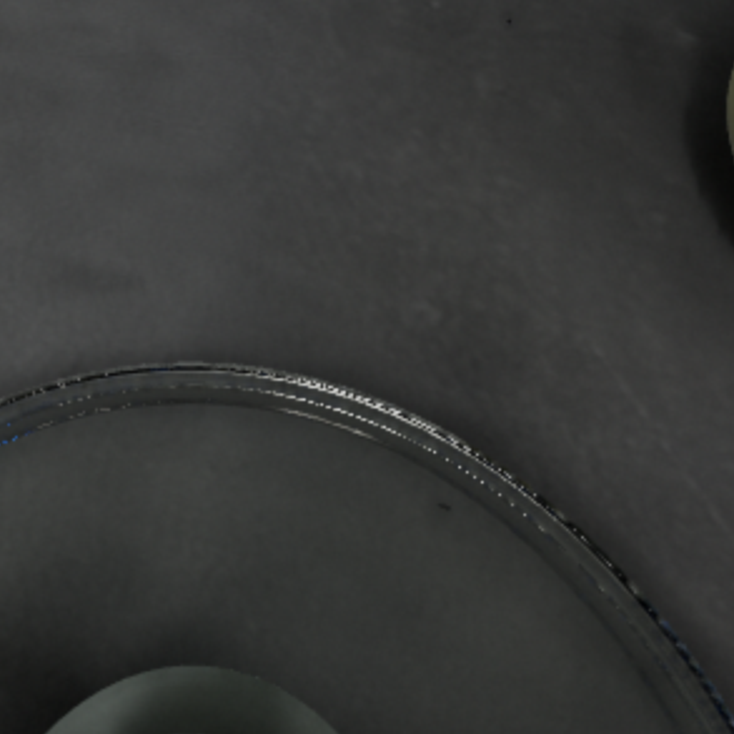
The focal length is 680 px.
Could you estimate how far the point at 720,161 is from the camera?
295 millimetres

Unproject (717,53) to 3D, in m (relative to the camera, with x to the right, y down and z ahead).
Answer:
(0.144, -0.139, 0.339)

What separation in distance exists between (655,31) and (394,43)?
0.395ft

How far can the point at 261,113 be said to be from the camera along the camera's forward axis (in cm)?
26.7

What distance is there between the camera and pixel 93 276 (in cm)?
20.7

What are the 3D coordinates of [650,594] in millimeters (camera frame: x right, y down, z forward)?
(64, 55, 190)

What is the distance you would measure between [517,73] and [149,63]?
0.516ft

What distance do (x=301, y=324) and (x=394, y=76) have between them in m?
0.14

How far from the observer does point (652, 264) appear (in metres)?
0.26

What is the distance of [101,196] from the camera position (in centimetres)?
22.6

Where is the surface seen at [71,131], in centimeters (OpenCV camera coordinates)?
(-11.7, -9.3, 24.2)

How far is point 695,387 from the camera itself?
9.05 inches

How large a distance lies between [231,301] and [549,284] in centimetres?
10.5

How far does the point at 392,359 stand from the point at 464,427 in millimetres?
29

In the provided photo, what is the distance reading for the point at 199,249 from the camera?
8.73 inches

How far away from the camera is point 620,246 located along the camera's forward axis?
25.9cm

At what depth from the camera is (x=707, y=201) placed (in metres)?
0.28
